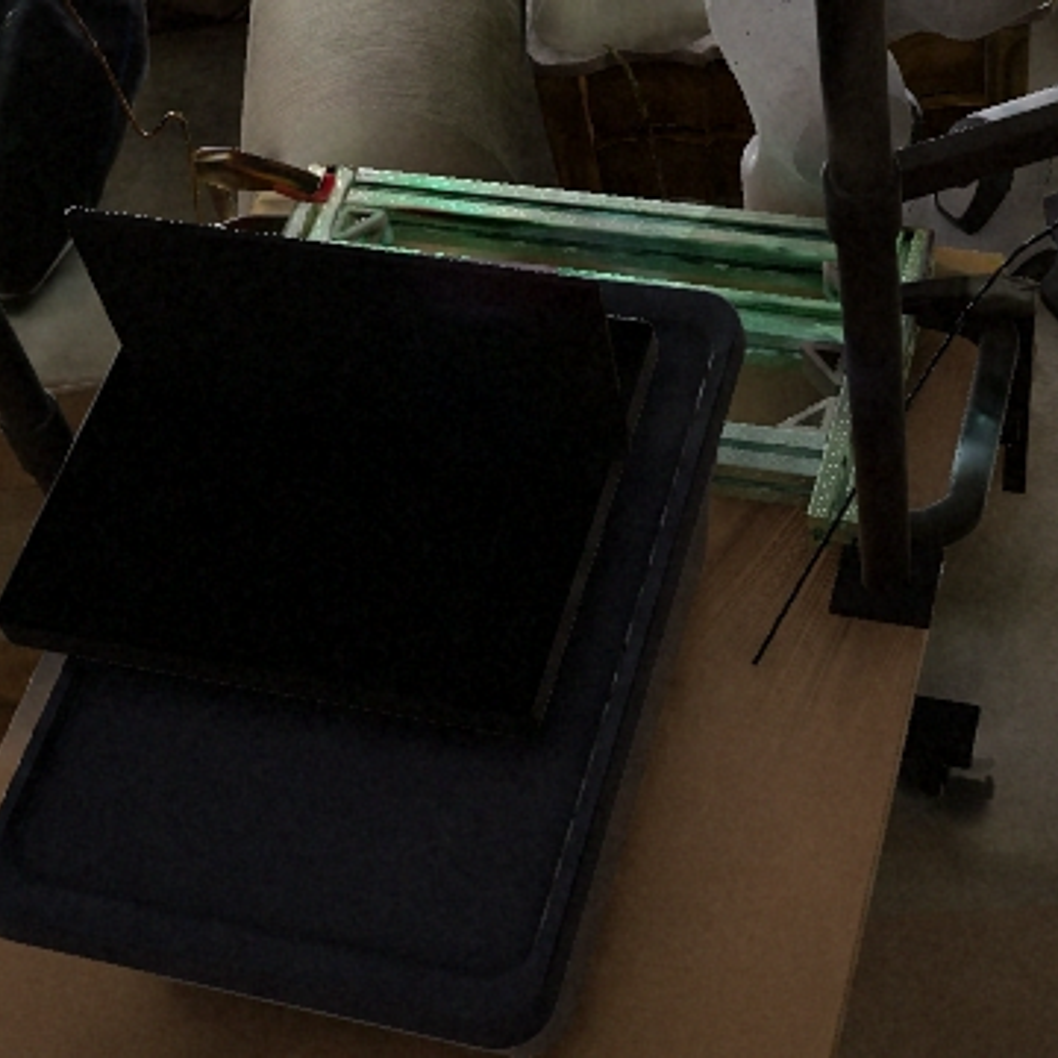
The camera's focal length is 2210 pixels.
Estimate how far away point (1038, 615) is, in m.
2.416
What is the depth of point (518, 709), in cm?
125.9
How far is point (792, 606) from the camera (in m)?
1.553
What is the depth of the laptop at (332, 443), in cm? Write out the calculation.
Real size ≈ 27.0 cm
Opposite edges: (286, 695), (368, 247)
Size in the image = √((368 - 286)² + (695 - 247)²) = 455 px
Distance = focal length · real size / size in the image = 2210 · 27.0 / 455 = 131.1 cm
